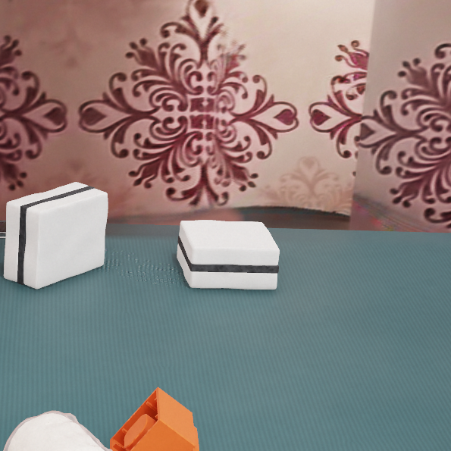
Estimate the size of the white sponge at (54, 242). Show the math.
Actual span: about 5.6 cm
Edges: (53, 282), (57, 187)
Apparent span = sqrt((57 - 53)^2 + (282 - 187)^2) = 95 px
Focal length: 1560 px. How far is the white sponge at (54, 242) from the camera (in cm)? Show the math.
Depth = focal length * actual span / apparent span = 1560 * 5.6 / 95 = 92.0 cm
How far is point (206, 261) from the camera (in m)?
0.873
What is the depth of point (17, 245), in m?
0.859
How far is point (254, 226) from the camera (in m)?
0.914
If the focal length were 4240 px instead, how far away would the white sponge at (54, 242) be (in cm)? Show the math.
Depth = focal length * actual span / apparent span = 4240 * 5.6 / 95 = 249.9 cm
